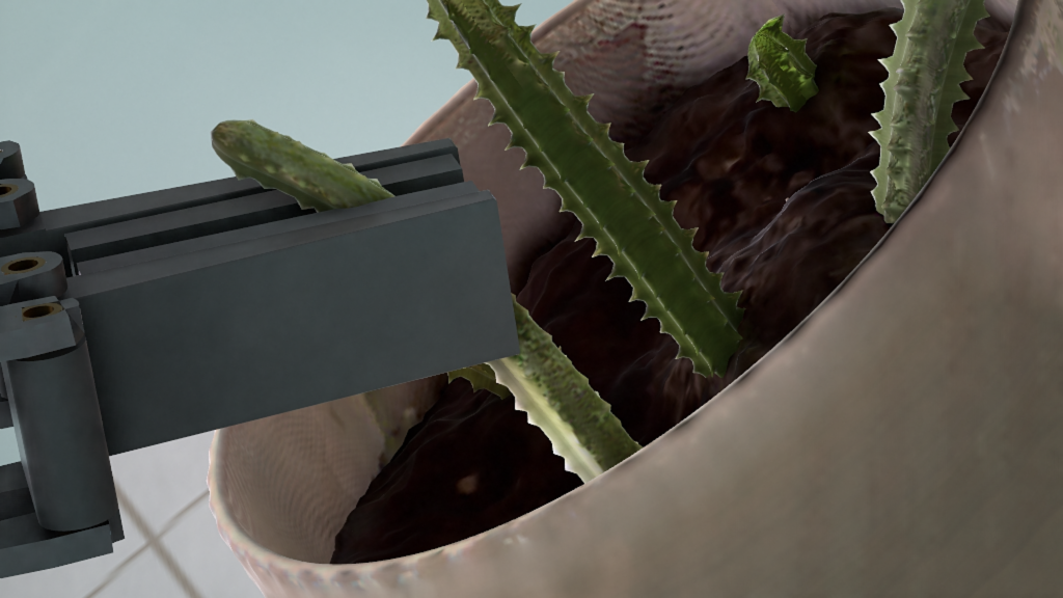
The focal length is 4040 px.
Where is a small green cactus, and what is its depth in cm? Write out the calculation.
Position in the image: (784, 73)
Edge pixels: (764, 23), (794, 111)
Size in the image = sqrt((794 - 764)**2 + (111 - 23)**2) = 93 px
Actual size ~ 1.5 cm
Distance = focal length * actual size / size in the image = 4040 * 1.5 / 93 = 65.2 cm
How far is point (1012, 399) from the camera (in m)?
0.542
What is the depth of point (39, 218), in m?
0.563
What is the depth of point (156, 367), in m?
0.537
